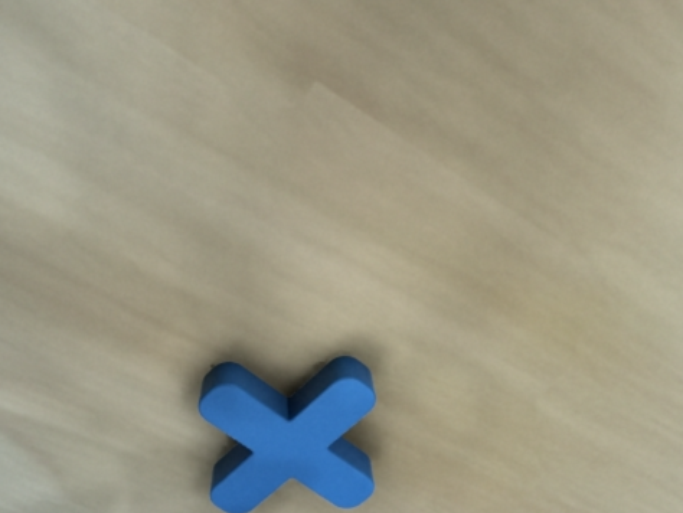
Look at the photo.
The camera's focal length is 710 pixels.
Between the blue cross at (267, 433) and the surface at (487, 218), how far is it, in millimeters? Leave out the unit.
67
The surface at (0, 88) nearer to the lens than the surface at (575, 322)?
yes
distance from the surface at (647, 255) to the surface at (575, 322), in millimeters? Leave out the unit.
21
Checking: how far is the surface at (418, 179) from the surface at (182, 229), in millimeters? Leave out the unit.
48
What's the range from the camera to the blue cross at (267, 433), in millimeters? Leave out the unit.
158
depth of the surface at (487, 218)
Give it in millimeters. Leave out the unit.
147
